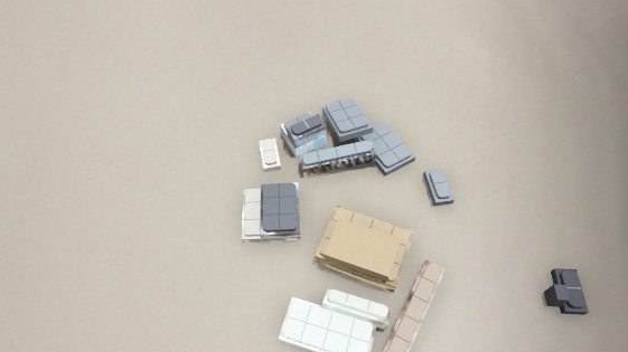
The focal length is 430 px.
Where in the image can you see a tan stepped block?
[343, 244]

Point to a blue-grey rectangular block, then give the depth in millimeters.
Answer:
(385, 142), 194 millimeters

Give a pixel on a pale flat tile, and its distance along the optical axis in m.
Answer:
(330, 325), 0.151 m

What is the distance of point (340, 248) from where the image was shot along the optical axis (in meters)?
0.158

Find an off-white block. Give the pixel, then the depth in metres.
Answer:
(254, 221), 0.174 metres

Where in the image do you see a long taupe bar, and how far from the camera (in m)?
(418,303), 0.155 m

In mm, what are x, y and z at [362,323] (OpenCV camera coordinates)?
(17, 52, 151)

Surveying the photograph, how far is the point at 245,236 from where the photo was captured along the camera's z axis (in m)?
0.172

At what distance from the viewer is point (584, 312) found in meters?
0.155

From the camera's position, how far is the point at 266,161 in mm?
190

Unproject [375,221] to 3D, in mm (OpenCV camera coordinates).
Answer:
(24, 18, 169)

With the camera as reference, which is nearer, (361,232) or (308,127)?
(361,232)

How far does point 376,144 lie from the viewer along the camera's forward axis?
0.634 feet

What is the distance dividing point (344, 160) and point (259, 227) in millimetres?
46

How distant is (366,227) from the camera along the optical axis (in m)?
0.163

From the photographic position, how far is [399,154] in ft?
0.623

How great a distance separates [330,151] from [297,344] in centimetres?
8.0

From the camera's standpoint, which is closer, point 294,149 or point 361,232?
point 361,232

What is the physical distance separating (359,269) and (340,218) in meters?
0.023

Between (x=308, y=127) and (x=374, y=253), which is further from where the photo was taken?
(x=308, y=127)

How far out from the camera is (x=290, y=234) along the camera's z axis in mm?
169

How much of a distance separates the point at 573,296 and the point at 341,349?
83mm
